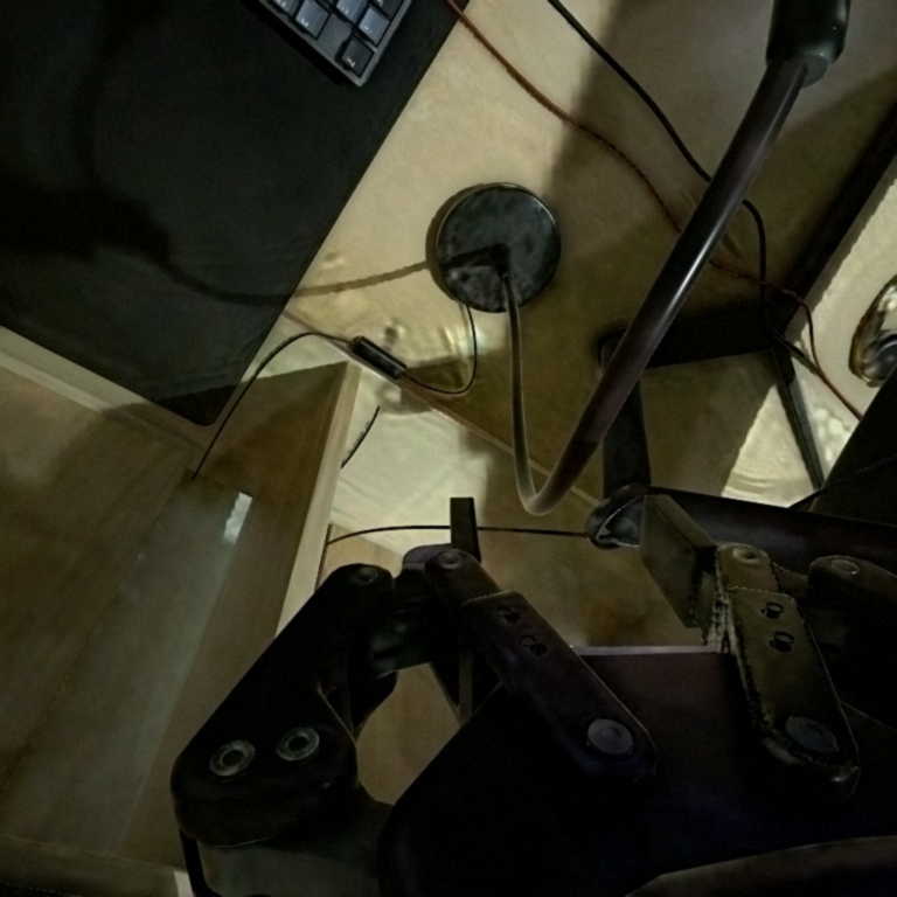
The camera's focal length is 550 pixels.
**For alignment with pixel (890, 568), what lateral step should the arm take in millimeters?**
227 right

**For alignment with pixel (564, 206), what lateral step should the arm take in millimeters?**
76 right

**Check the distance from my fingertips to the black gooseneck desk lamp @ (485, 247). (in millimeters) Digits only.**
408

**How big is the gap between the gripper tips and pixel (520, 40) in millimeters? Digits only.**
444

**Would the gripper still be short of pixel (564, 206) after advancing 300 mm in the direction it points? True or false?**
True

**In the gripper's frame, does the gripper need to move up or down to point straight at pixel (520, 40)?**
up

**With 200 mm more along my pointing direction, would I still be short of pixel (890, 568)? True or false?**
False

